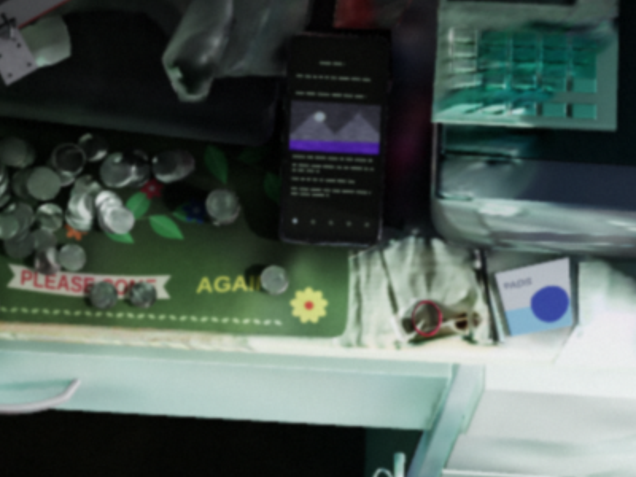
From where the picture was taken, the black smartphone at pixel 353,148 is about 240 centimetres away.
Looking through the camera, the wrinkled cloth at pixel 382,275 is about 240 centimetres away.
The distance between the lens and the calculator at pixel 511,15 is 228 centimetres.
The distance from the camera to the spot at 274,275 is 239 centimetres.
The spot at 62,347 appears at a camera distance of 240 centimetres.
As the crow flies, the black smartphone at pixel 353,148 to the calculator at pixel 511,15 is 19 centimetres.
In this image, the depth of the spot at 385,425 is roughly 255 centimetres.
